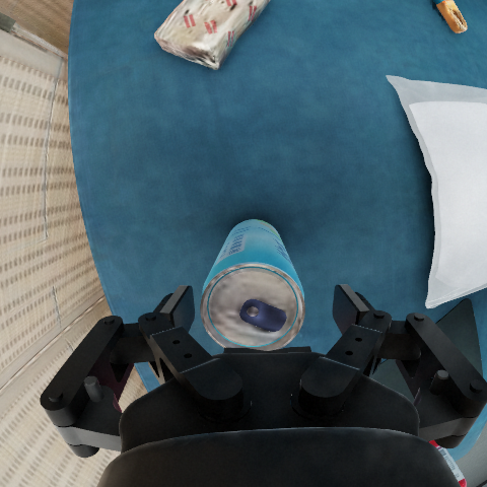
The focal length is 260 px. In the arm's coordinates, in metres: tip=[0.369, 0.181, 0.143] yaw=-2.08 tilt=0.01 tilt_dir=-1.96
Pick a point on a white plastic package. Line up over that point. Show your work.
White plastic package: at (481, 206)
Spot straight below the gripper: (260, 249)
Gap right in the picture: about 0.232 m
Gap up in the picture: about 0.058 m
Picture right, in the arm's axes = (cos(yaw), sin(yaw)) = (cos(-2.08), sin(-2.08)) = (-0.487, -0.873)
Picture up, in the arm's axes = (-sin(yaw), cos(yaw)) = (0.873, -0.487)
Move = gap right * picture right + gap up * picture up = 0.232 * (-0.487, -0.873) + 0.058 * (0.873, -0.487) = (-0.062, -0.231) m
Target = tip + move = (0.369, 0.181) + (-0.062, -0.231) = (0.307, -0.050) m
Length of the move = sqrt((-0.062)^2 + (-0.231)^2) = 0.239 m
Lined up to begin with (within 0.02 m)? 0.239 >= 0.02, so no
